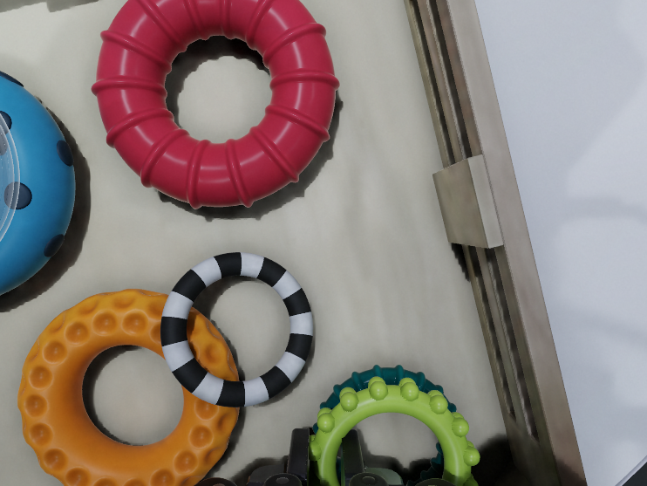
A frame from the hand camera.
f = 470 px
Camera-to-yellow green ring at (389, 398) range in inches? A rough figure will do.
7
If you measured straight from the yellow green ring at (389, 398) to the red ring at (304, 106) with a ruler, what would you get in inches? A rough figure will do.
4
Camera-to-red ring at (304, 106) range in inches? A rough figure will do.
7
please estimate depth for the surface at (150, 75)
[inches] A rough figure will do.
7
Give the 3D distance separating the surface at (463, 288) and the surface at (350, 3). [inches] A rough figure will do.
5
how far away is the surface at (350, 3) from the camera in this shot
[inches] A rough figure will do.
8
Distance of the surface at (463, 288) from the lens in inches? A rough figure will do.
8
